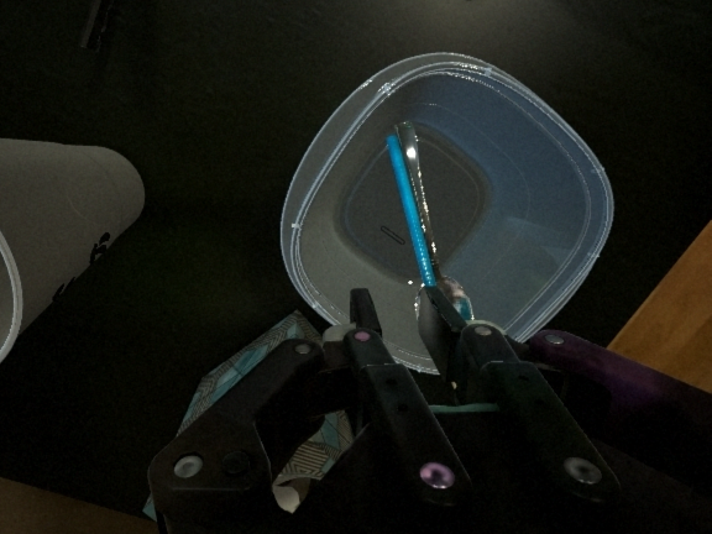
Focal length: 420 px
In the camera on the hand, the blue rod seen at x=408, y=204 is how much up or down from the gripper center line? Answer in a sentence.
In the wrist camera image, the vertical offset of the blue rod seen at x=408, y=204 from the gripper's pointing line is 2.1cm up.
Gripper needs to face the spot at x=294, y=156. What's the shift across and up/down? Answer in a sentence.
The planar move that aligns the end effector with the spot at x=294, y=156 is 4.3cm left and 4.8cm up.
left or right for the spoon seen at x=451, y=292
Answer in a sentence.
In this image, the spoon seen at x=451, y=292 sits on the gripper's right.
How far the fingers are from the spot at x=99, y=279? Answer in a sentence.
From the fingertips, the distance to the spot at x=99, y=279 comes to 25.3cm.
The blue rod seen at x=408, y=204: left or right of the hand? Answer in a sentence.
Compared with the jaws, the blue rod seen at x=408, y=204 is off to the right.
How much reach is still needed along the approach axis to get level with the spoon seen at x=451, y=292? Answer in a sentence.
Along the gripper's pointing direction, the spoon seen at x=451, y=292 lies ahead of the fingertips by 9.4cm.
Determine if the end effector, advanced 6.5cm along its pointing direction, would still be short of the blue rod seen at x=408, y=204.
Yep
After going 20cm forward, am I still short of the spot at x=294, y=156?
Nope
